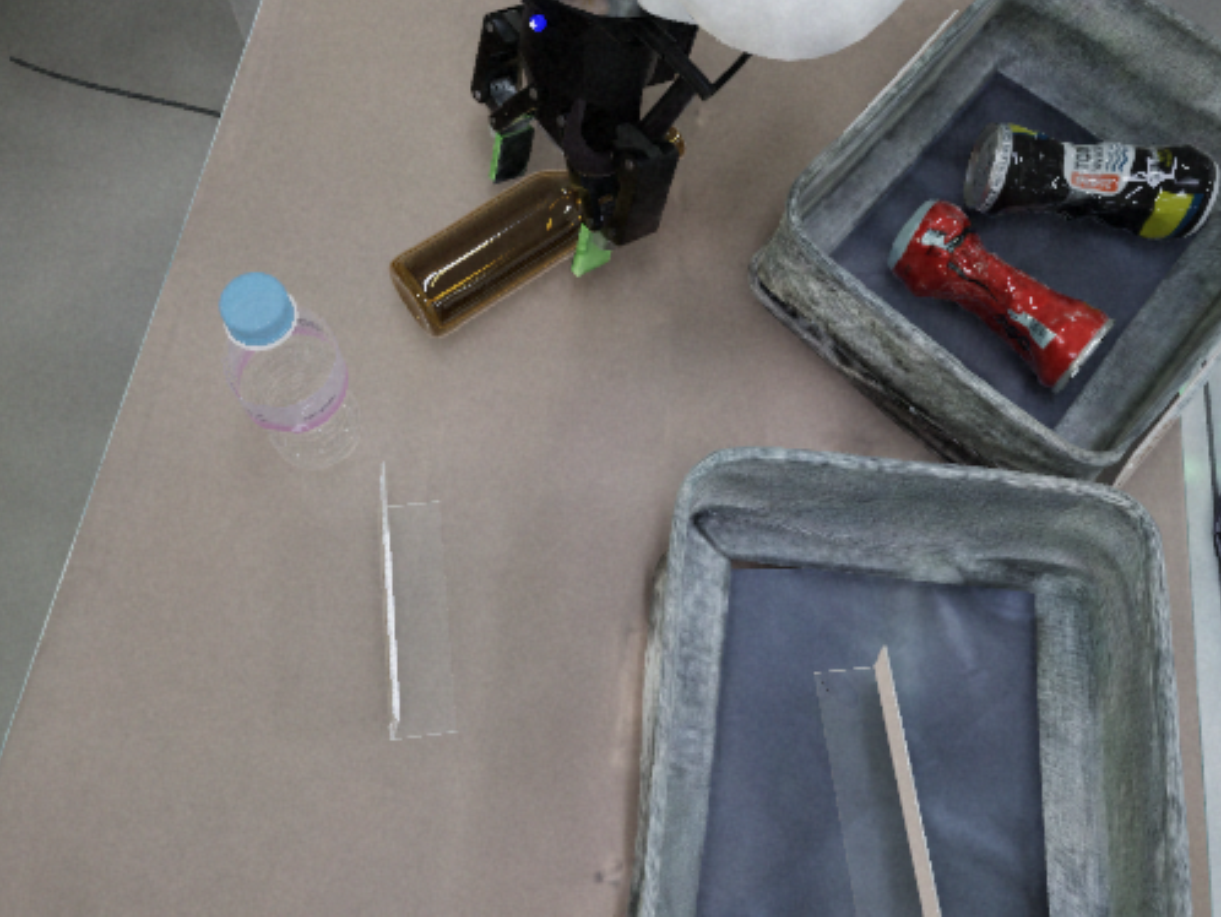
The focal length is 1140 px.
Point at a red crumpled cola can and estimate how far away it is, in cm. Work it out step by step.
Position in the image: (1011, 302)
Opposite edges: (902, 227), (1088, 360)
Apparent size = sqrt((1088 - 902)**2 + (360 - 227)**2) = 229 px
True size ~ 12.3 cm
Depth = focal length * true size / apparent size = 1140 * 12.3 / 229 = 61.2 cm
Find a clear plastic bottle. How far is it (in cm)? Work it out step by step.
Position in the image: (290, 393)
Opposite edges: (245, 411), (345, 361)
Apparent size = sqrt((345 - 245)**2 + (411 - 361)**2) = 112 px
True size ~ 5.3 cm
Depth = focal length * true size / apparent size = 1140 * 5.3 / 112 = 53.9 cm
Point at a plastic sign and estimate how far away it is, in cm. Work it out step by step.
Position in the image: (425, 707)
Opposite edges: (410, 503), (422, 735)
Apparent size = sqrt((422 - 410)**2 + (735 - 503)**2) = 232 px
True size ~ 12.1 cm
Depth = focal length * true size / apparent size = 1140 * 12.1 / 232 = 59.5 cm
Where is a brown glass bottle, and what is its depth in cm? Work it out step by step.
Position in the image: (535, 214)
Opposite edges: (469, 211), (517, 290)
Apparent size = sqrt((517 - 469)**2 + (290 - 211)**2) = 92 px
True size ~ 5.3 cm
Depth = focal length * true size / apparent size = 1140 * 5.3 / 92 = 65.7 cm
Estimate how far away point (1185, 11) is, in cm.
189.3
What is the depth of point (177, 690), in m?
0.59
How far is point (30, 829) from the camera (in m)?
0.56
